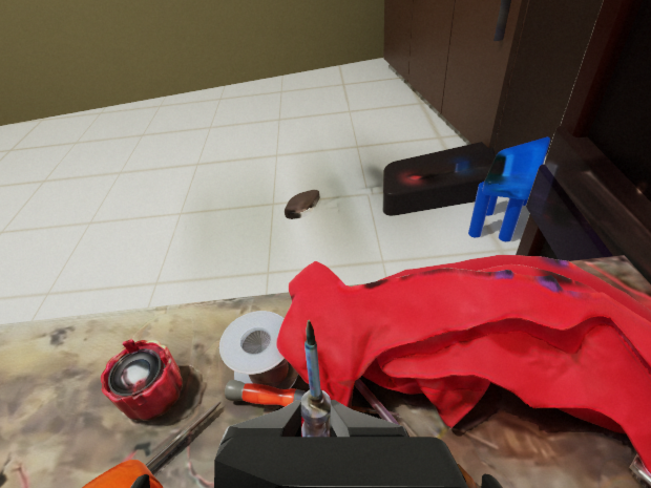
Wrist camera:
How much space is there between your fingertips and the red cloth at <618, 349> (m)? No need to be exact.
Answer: About 0.19 m.
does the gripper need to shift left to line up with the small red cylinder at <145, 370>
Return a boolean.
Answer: true
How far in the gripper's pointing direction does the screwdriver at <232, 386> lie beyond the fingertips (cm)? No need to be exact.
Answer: Still 9 cm.
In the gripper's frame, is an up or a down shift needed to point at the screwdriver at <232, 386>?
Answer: Go down.
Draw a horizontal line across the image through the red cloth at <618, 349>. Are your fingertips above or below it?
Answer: In the image, the fingertips are below the red cloth at <618, 349>.
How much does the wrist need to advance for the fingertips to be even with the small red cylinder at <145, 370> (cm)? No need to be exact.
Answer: I'd say 8 cm.
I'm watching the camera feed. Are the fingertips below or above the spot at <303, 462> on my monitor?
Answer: The fingertips appear above the spot at <303, 462> in the shot.
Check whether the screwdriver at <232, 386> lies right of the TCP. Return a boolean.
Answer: false
